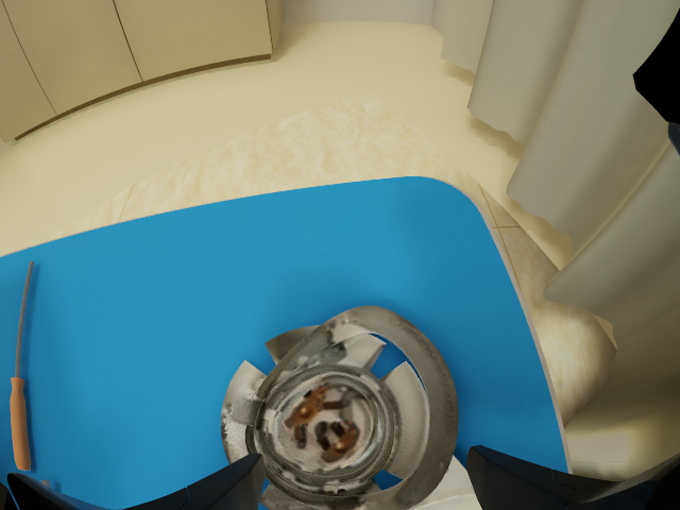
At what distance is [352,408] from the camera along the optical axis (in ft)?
0.40

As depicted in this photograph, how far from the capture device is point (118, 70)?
0.82 metres

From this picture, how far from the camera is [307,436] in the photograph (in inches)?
4.59

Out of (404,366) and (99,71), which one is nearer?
(404,366)

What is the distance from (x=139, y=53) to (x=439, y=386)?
4.257 feet

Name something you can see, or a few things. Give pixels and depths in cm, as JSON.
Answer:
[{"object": "round mechanical component", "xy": [326, 422], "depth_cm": 11.7}, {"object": "screwdriver", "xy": [18, 381], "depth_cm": 11.5}]

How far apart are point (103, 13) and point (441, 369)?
1.34 meters

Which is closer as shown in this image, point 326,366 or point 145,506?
point 145,506

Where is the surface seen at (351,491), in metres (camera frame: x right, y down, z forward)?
(0.005, 0.105, 0.108)

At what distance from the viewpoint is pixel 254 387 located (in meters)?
0.14

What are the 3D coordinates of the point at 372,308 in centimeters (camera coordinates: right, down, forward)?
(1.5, 2.6, 14.4)

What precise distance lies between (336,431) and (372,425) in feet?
0.05

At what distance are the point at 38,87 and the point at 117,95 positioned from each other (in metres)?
0.43

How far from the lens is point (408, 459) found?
0.379 ft

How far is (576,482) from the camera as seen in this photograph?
44 millimetres

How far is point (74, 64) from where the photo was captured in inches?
28.38

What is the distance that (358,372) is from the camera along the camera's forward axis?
12.8cm

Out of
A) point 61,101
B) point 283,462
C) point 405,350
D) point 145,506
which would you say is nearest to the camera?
point 145,506
